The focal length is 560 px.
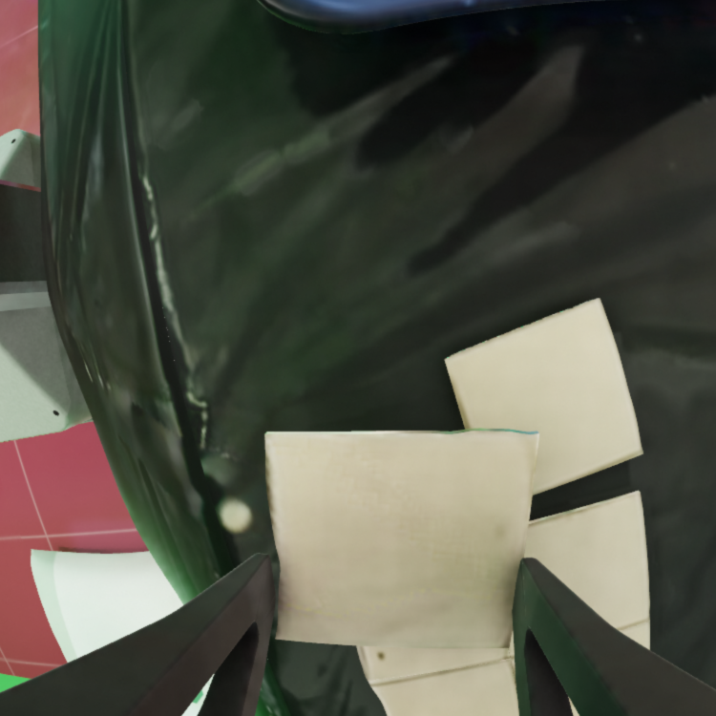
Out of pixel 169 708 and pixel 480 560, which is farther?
pixel 480 560

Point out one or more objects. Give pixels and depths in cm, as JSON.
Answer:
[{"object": "cream dough sheet", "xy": [578, 358], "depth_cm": 15.7}]

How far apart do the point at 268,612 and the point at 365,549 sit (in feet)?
0.082

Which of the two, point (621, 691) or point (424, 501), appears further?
point (424, 501)

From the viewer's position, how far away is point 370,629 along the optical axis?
0.360 feet

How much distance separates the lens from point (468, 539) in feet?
0.343

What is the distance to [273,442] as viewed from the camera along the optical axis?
4.17 inches

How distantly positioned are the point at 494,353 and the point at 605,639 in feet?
0.338

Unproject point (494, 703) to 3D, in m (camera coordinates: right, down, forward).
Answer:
(0.049, 0.129, 0.176)

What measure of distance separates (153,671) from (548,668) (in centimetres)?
6.9

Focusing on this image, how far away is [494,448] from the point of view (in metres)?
0.102

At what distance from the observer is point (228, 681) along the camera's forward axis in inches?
3.60

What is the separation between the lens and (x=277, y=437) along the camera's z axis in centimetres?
10.6

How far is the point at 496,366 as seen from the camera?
0.525 feet

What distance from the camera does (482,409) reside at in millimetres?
162

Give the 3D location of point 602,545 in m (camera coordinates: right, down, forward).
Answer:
(0.080, 0.062, 0.163)
